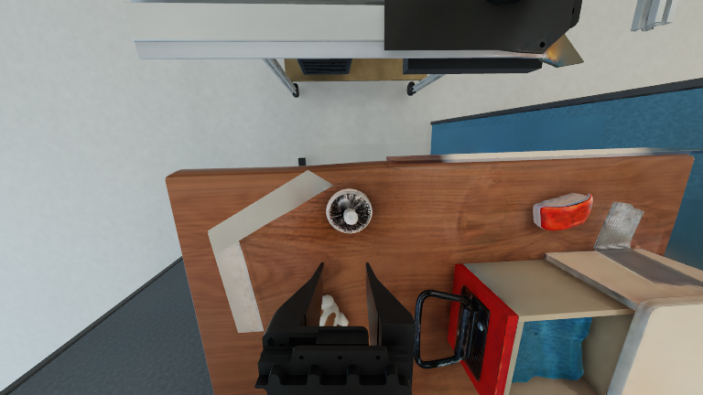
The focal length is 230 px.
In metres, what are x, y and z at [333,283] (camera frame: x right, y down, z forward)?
(-0.021, 0.104, 0.271)

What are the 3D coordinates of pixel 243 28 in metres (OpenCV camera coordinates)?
(-0.086, -0.135, 0.181)

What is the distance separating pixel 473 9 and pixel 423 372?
16.54 inches

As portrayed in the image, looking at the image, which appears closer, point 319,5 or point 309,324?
point 309,324

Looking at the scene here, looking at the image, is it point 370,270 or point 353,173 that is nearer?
point 370,270

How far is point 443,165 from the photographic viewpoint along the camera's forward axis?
0.815ft

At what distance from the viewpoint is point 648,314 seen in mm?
184

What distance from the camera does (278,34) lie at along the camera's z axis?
0.601 feet

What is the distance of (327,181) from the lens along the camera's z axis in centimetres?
24.1

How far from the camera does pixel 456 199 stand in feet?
0.846

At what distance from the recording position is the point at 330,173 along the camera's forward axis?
9.44 inches

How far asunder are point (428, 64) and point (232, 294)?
1.079 ft

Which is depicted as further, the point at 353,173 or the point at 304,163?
the point at 304,163

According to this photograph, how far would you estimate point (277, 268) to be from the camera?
0.856 feet

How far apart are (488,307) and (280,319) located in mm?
197

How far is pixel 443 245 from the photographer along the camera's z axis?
270mm

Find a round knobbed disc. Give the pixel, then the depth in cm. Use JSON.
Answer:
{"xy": [347, 218], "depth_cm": 21.5}

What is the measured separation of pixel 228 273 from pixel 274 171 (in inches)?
5.13
